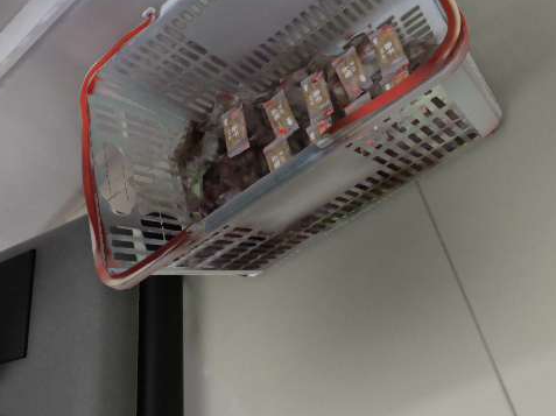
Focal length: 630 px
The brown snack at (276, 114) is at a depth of 0.852 meters.
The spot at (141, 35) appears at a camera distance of 0.820 meters.
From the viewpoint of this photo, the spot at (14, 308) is 0.894 meters away.
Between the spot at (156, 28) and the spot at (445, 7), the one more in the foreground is the spot at (445, 7).
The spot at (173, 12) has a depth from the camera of 0.798 meters.
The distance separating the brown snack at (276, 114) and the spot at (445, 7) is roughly 0.364 meters.
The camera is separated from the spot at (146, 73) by 0.874 meters.
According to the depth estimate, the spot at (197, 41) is 0.842 meters from the camera.
